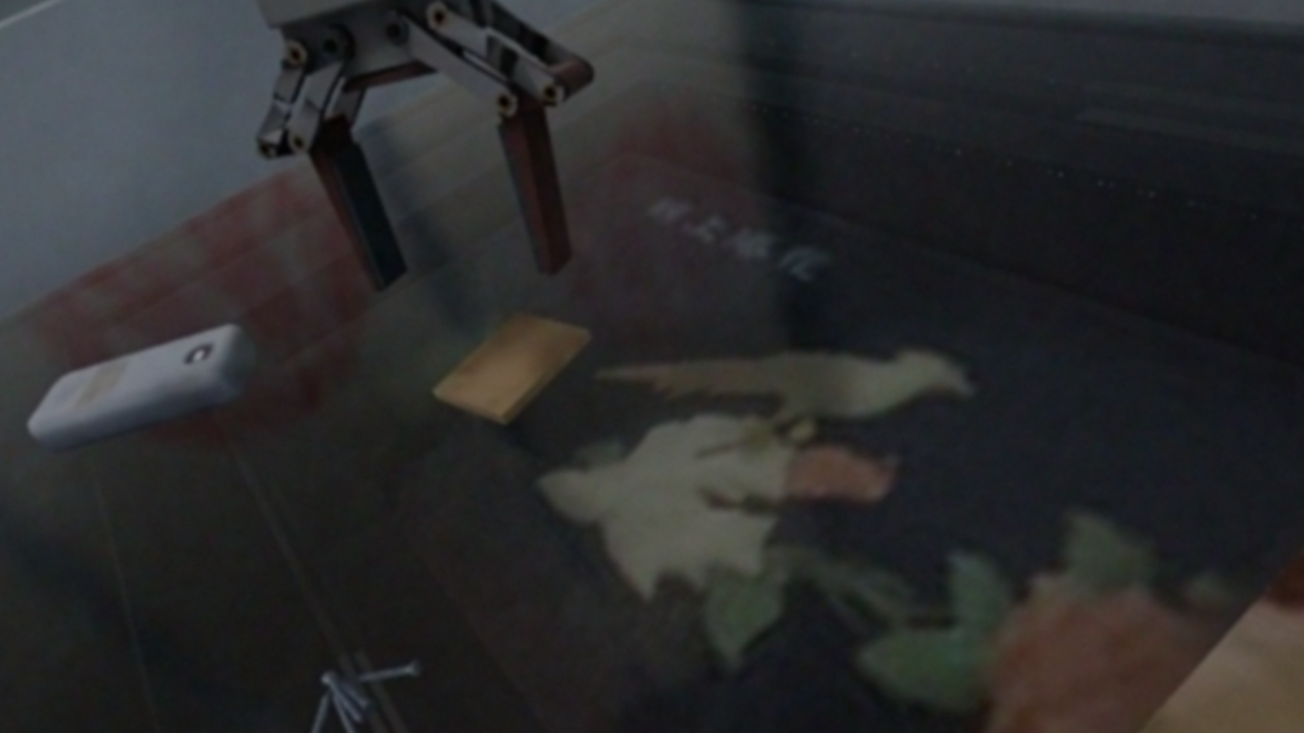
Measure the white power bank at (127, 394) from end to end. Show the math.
Real size ≈ 15.6 cm
Endpoints: (28, 424), (255, 356)
Size in pixels = √((255 − 28)² + (424 − 356)²) = 237 px
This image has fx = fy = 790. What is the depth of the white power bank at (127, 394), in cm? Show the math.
Distance from the camera = focal length × real size / size in pixels = 790 × 15.6 / 237 = 52.0 cm
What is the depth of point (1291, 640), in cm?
23.3
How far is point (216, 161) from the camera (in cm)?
83.8
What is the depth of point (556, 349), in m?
0.46
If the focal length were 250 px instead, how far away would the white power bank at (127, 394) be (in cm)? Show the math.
Distance from the camera = focal length × real size / size in pixels = 250 × 15.6 / 237 = 16.5 cm
